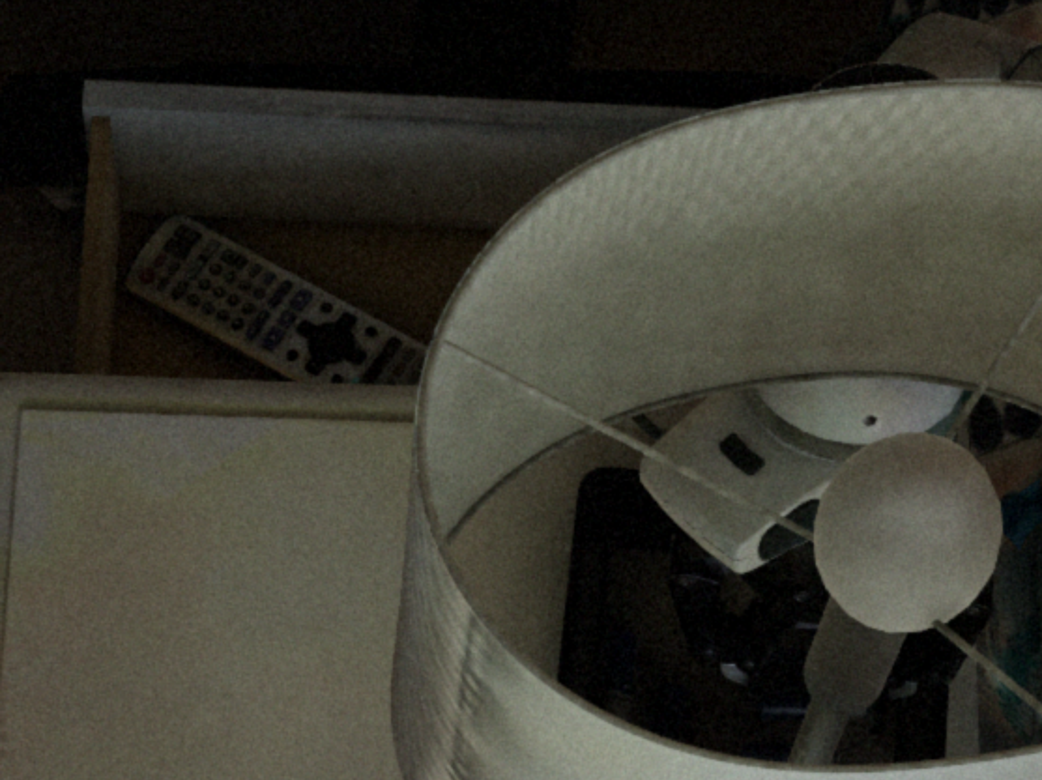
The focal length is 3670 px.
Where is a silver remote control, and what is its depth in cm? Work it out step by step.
Location: (320, 328)
Opposite edges: (254, 360), (299, 277)
Size in pixels = √((299 - 254)² + (360 - 277)²) = 94 px
Physical size ≈ 5.1 cm
Depth = focal length · physical size / size in pixels = 3670 · 5.1 / 94 = 199.1 cm
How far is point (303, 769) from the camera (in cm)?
164.1
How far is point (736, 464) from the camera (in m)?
1.454
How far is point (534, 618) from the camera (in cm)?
167.9
